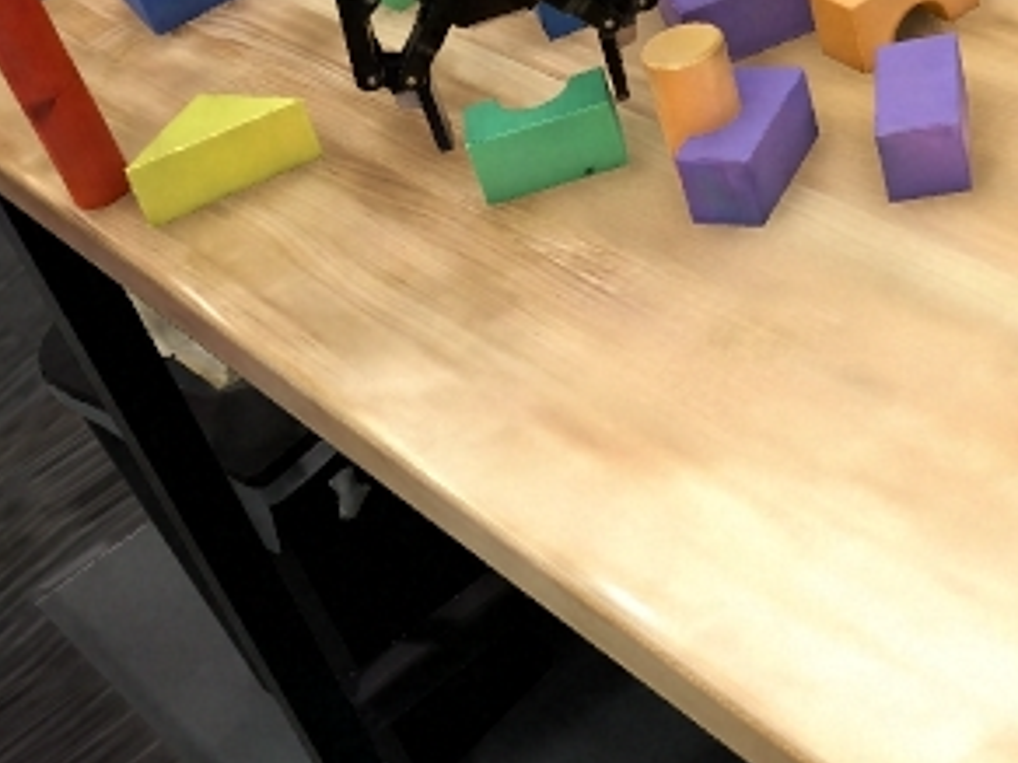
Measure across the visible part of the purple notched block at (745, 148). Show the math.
Physical span ≈ 8.9 cm
Opposite edges: (699, 223), (797, 66)
Span in the image = √((797 - 699)² + (223 - 66)²) = 185 px
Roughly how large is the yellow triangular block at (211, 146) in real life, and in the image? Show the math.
Physical span ≈ 10.3 cm
Opposite edges: (129, 181), (304, 107)
Span in the image = √((304 - 129)² + (181 - 107)²) = 190 px
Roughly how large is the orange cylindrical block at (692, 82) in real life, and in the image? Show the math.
Physical span ≈ 5.3 cm
Opposite edges: (675, 25), (708, 132)
Span in the image = √((708 - 675)² + (132 - 25)²) = 112 px
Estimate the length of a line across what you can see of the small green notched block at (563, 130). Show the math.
Physical span ≈ 7.6 cm
Opposite edges: (472, 158), (618, 114)
Span in the image = √((618 - 472)² + (158 - 114)²) = 152 px
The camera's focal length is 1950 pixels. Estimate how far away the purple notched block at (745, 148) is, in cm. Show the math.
Distance = focal length · physical span / span in the image = 1950 · 8.9 / 185 = 93.8 cm
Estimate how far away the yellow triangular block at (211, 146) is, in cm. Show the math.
Distance = focal length · physical span / span in the image = 1950 · 10.3 / 190 = 105.7 cm
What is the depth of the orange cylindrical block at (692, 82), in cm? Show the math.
Distance = focal length · physical span / span in the image = 1950 · 5.3 / 112 = 92.3 cm
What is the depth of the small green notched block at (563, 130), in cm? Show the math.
Distance = focal length · physical span / span in the image = 1950 · 7.6 / 152 = 97.5 cm
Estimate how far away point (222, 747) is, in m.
2.199
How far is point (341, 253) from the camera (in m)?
1.005
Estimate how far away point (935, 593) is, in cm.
71.6
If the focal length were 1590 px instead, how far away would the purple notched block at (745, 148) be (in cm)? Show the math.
Distance = focal length · physical span / span in the image = 1590 · 8.9 / 185 = 76.5 cm
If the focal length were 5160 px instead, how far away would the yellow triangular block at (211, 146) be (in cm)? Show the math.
Distance = focal length · physical span / span in the image = 5160 · 10.3 / 190 = 279.7 cm
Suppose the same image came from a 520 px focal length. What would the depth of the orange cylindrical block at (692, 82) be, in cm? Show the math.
Distance = focal length · physical span / span in the image = 520 · 5.3 / 112 = 24.6 cm
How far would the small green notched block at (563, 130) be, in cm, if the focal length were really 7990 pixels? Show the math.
Distance = focal length · physical span / span in the image = 7990 · 7.6 / 152 = 399.5 cm
